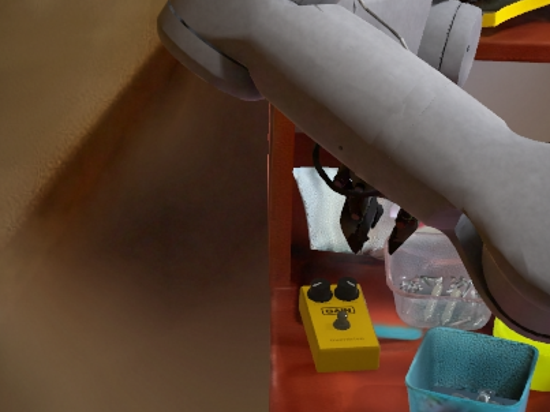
**Question:** Depth difference? the small yellow pedal at 341,343 vs. pixel 487,288. A rough figure will do. Tell me briefly.
**Answer:** Close to 0.5 meters.

**Question:** How far does the camera sit from the blue tub at 442,366? A rough figure will do. Tell me briefly.
**Answer:** That's 2.1 meters.

**Question:** Between pixel 436,288 and pixel 467,214, what's closest to the camera? Tell me briefly.
**Answer:** Pixel 467,214 is nearer the lens.

**Question:** Between the blue tub at 442,366 and the small yellow pedal at 341,343, what's the distance? A rough figure will do. Tell me briefly.
**Answer:** 0.1 meters

